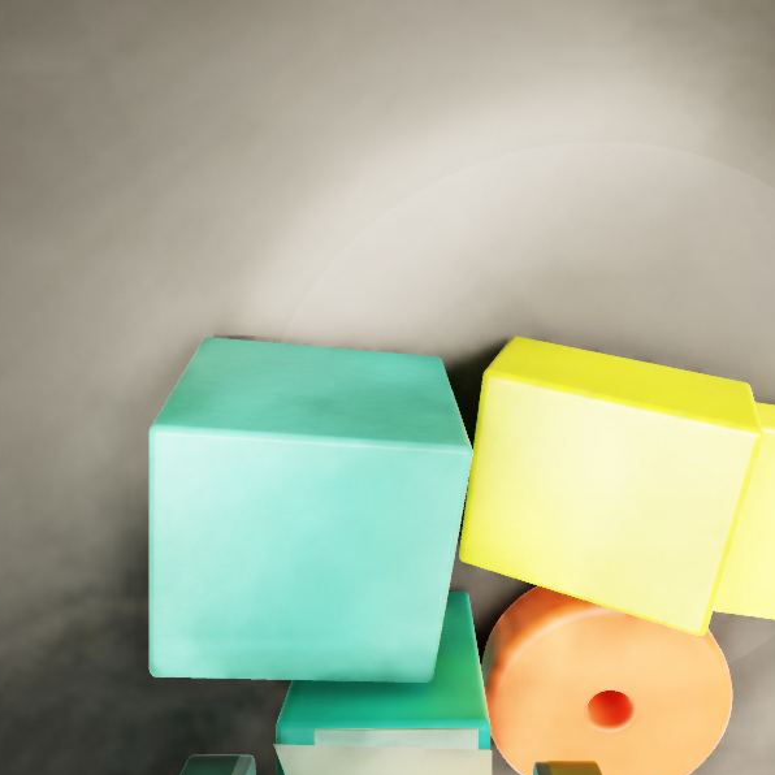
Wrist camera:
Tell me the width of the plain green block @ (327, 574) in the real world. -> 31 mm
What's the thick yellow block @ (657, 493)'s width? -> 29 mm
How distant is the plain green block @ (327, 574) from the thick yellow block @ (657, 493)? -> 37 mm
